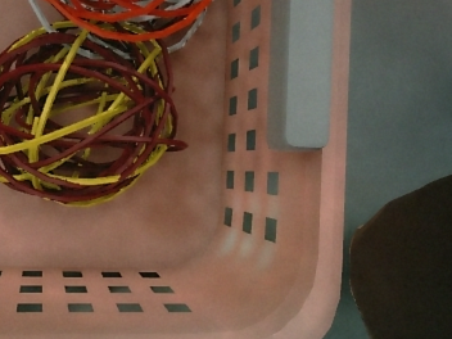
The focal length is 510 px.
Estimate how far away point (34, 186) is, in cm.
18.8
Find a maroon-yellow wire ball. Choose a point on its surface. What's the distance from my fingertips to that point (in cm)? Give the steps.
Where the fingertips would meet: pixel (111, 212), depth ≈ 7.4 cm
Maroon-yellow wire ball: pixel (136, 162), depth ≈ 18.2 cm
Forward = object depth - fingertip depth = 18.2 - 7.4 = 10.8 cm
Right of the fingertips ≈ -0.1 cm
Down from the fingertips ≈ -0.7 cm
Total distance = √(forward² + right² + down²) = √(10.8² + (-0.1)² + (-0.7)²) = 10.8 cm
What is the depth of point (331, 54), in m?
0.147
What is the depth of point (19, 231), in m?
0.209
